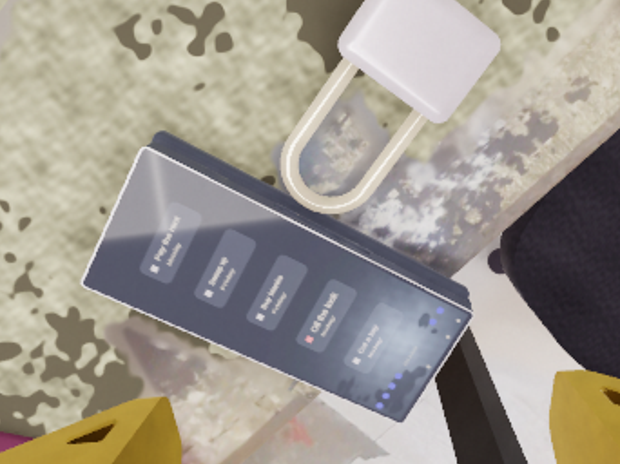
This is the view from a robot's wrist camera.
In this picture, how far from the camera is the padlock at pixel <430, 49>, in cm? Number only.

23.2

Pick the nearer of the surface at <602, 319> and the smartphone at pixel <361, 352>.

smartphone at pixel <361, 352>

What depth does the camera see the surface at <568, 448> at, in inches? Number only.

3.4

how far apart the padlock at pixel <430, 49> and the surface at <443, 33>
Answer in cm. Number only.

0.8

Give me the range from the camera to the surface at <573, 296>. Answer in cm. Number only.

74.0

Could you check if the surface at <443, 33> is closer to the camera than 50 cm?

Yes

